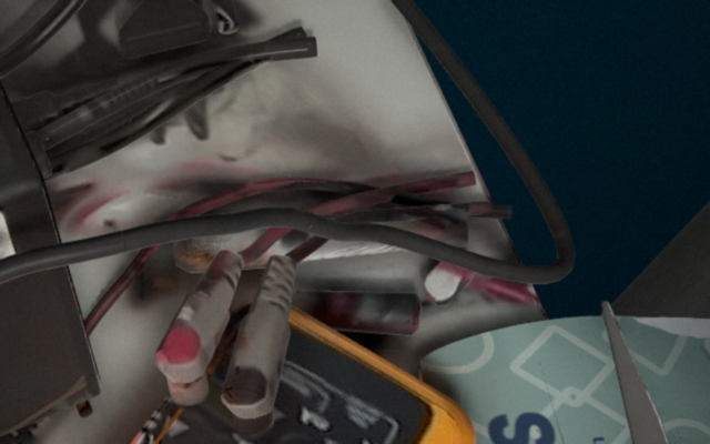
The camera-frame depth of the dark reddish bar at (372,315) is 62.0cm.
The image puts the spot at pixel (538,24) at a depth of 156.4cm.
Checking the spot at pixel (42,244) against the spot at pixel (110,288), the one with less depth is the spot at pixel (42,244).
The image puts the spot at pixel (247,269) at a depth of 63.5cm.
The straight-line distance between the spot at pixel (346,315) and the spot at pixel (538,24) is 96.6cm.
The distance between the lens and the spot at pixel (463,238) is 63.2cm.
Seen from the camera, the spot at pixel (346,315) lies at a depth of 62.1cm.
